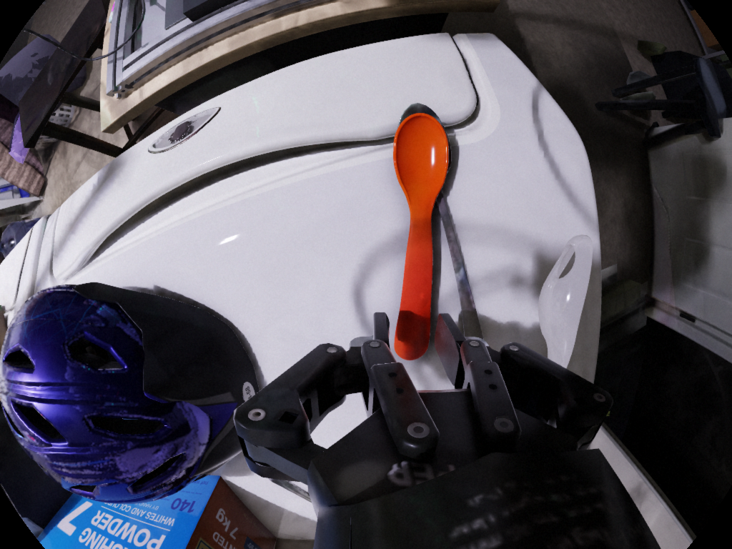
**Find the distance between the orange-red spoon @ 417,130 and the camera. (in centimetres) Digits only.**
16.6

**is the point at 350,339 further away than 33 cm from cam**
no

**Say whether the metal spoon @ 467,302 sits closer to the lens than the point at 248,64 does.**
yes

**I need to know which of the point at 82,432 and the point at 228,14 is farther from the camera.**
point at 228,14

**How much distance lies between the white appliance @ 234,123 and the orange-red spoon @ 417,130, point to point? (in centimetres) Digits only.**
15.4

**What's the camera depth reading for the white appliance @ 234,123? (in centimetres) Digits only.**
20.6

